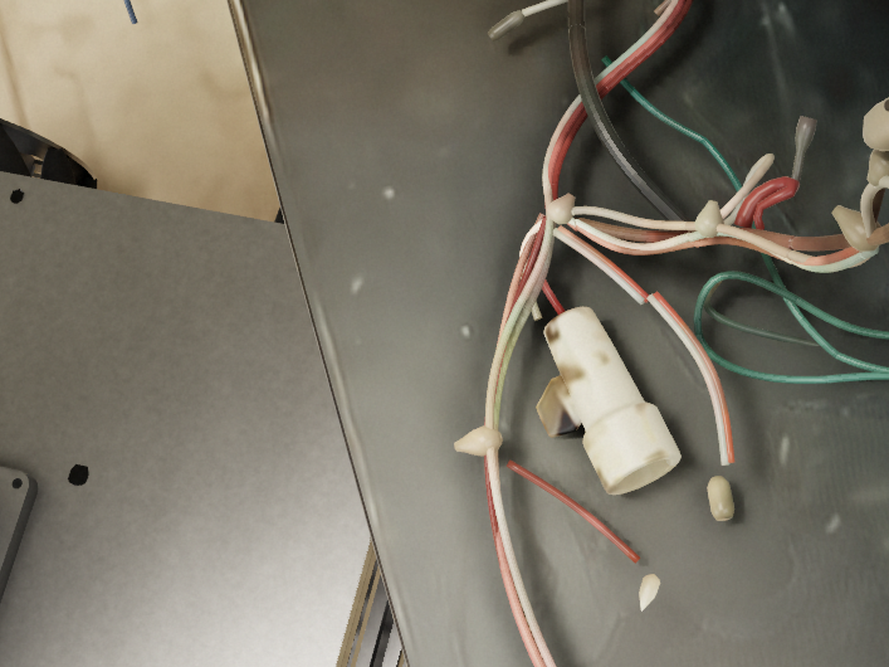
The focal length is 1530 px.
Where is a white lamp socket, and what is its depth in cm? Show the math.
Position in the image: (587, 375)
Edge pixels: (544, 333), (644, 485)
Apparent size = √((644 − 544)² + (485 − 333)²) = 182 px
Physical size ≈ 4.8 cm
Distance = focal length × physical size ÷ apparent size = 1530 × 4.8 ÷ 182 = 40.4 cm
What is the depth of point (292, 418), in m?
0.928
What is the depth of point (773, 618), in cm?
39.0
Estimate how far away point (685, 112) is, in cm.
43.4
